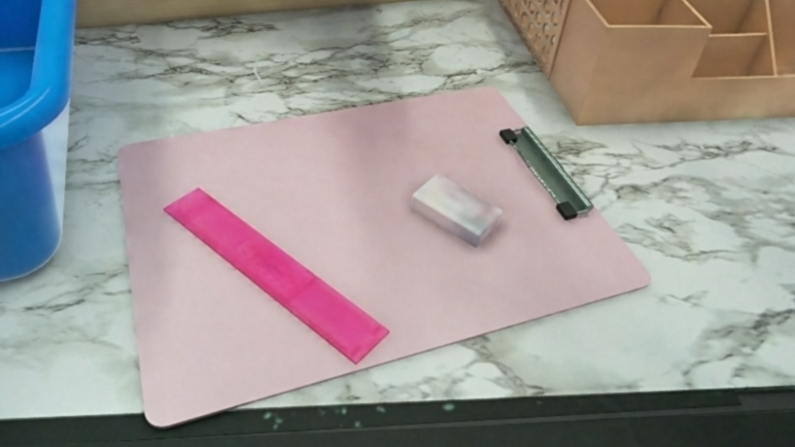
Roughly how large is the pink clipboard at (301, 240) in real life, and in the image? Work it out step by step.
True span ≈ 30.4 cm
Edge pixels: (132, 290), (560, 165)
Span in pixels = sqrt((560 - 132)^2 + (290 - 165)^2) = 446 px
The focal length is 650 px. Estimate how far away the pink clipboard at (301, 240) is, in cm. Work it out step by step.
Depth = focal length * true span / span in pixels = 650 * 30.4 / 446 = 44.3 cm
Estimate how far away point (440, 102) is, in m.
0.534
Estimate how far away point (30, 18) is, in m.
0.539
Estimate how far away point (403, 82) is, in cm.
55.8
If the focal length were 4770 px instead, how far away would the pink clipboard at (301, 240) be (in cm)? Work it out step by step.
Depth = focal length * true span / span in pixels = 4770 * 30.4 / 446 = 325.1 cm
